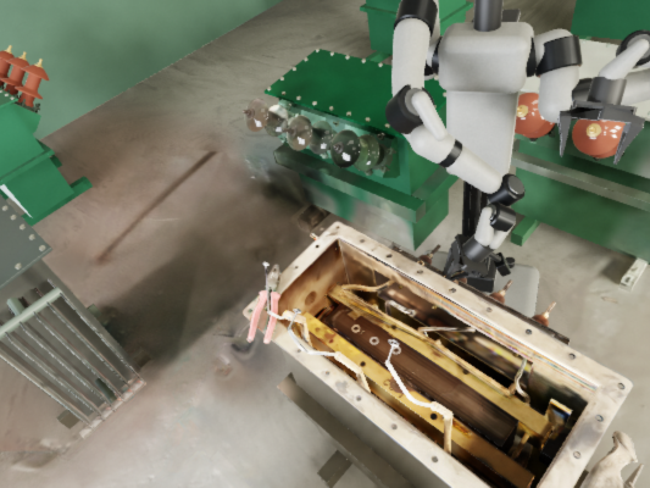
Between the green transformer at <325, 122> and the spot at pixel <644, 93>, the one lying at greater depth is the green transformer at <325, 122>.
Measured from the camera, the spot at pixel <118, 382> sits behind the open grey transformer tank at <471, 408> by 36.7in.
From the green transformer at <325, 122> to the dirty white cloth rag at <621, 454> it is 57.1in.
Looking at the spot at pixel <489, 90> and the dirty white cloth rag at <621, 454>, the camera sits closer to the dirty white cloth rag at <621, 454>.
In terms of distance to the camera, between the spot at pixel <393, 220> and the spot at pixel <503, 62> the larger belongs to the spot at pixel <393, 220>.
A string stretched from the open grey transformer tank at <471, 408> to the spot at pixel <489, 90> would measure 28.5in.
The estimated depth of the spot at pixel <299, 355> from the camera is 42.5in.
